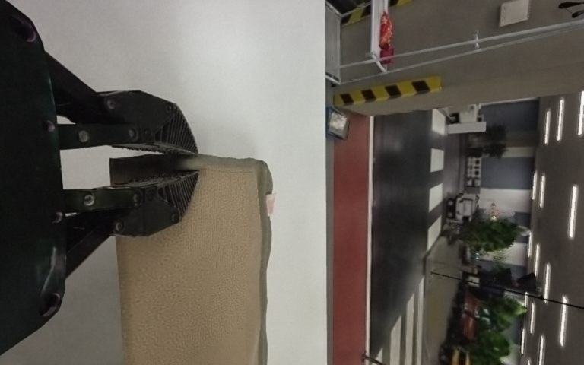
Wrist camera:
Question: What's the depth to the point at <298, 153> (centimeters)?
Answer: The depth is 49.8 cm.

Question: Report the point-to-point distance between the snack bag at <385, 23> and the point at <377, 23>. Use centimeters.
Answer: My estimate is 5.7 cm.

Question: From where this photo was taken, how far away is the snack bag at <385, 23> (centimeters)?
Answer: Looks like 167.7 cm.

